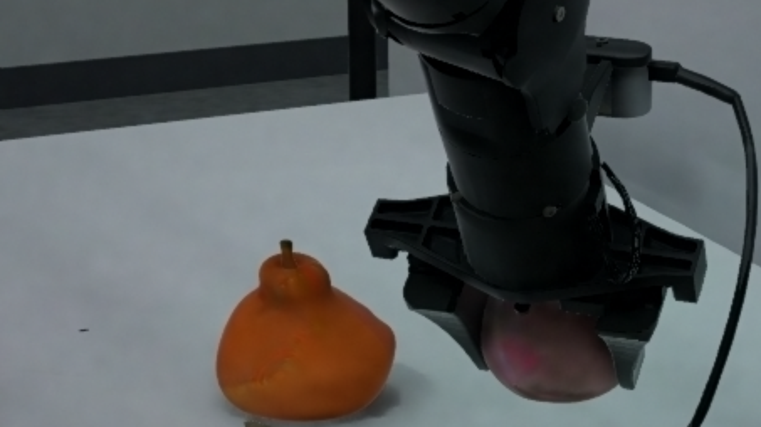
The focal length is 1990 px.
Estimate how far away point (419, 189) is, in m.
1.38
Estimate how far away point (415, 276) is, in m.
0.86
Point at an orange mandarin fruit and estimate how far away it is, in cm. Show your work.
Position in the image: (308, 367)
Edges: (236, 304), (370, 402)
Size in the image = √((370 − 236)² + (402 − 304)²) = 166 px
Physical size ≈ 8.5 cm
Distance = focal length × physical size / size in the image = 1990 × 8.5 / 166 = 101.9 cm
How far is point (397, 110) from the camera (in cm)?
157.8
